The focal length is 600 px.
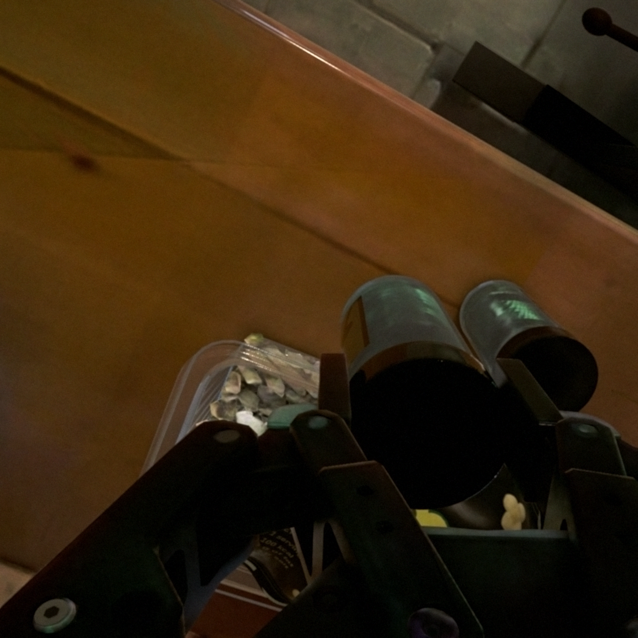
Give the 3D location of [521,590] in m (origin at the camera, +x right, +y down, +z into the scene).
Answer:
(0.029, 0.039, 0.086)

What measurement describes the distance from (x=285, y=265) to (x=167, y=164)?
0.279ft

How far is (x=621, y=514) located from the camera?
9.3cm

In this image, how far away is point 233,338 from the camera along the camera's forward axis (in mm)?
362

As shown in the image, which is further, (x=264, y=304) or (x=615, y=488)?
(x=264, y=304)

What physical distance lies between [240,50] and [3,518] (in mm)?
341

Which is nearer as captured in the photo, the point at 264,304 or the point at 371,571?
the point at 371,571

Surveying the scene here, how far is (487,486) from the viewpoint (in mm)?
289

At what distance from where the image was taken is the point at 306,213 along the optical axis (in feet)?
1.100

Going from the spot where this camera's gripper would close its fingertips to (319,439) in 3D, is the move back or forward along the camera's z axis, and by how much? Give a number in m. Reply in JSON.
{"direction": "back", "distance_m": 0.055}

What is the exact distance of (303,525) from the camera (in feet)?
0.415

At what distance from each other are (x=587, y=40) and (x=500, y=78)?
25.0 cm

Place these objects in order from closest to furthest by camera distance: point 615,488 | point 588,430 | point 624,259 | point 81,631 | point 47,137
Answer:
point 81,631 < point 615,488 < point 588,430 < point 47,137 < point 624,259

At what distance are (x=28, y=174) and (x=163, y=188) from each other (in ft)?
0.242

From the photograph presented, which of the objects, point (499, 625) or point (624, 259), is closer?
point (499, 625)

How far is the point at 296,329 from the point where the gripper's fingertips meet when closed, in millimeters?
192

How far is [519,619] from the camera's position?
0.081 metres

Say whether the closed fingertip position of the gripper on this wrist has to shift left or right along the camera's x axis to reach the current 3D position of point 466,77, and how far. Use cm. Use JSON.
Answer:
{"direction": "right", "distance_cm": 22.2}

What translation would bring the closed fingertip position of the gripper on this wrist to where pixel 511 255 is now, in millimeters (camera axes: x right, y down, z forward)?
(82, -56, 171)

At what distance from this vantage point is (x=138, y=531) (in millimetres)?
93

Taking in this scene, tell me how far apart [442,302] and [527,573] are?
27.2cm

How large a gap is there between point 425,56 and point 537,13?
0.704 feet

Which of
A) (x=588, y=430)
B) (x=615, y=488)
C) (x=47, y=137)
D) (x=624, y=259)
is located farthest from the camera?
(x=624, y=259)

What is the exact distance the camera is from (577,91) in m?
1.148

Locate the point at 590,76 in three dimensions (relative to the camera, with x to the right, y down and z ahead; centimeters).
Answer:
(51.7, -46.2, 113.9)

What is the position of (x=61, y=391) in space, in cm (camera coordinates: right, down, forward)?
(-16.1, 4.5, 37.5)

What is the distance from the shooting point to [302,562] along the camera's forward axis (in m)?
0.121
